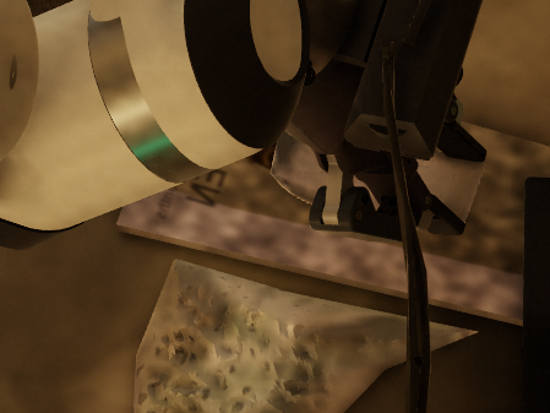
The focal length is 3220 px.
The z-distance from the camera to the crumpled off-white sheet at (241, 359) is 5.6 feet.
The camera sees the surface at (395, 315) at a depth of 5.7 feet.
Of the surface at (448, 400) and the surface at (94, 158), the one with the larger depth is the surface at (448, 400).
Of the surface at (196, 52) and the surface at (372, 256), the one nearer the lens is the surface at (196, 52).
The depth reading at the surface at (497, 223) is 5.8 feet.
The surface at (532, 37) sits 5.9 feet from the camera.
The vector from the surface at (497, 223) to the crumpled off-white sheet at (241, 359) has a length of 0.5 feet.
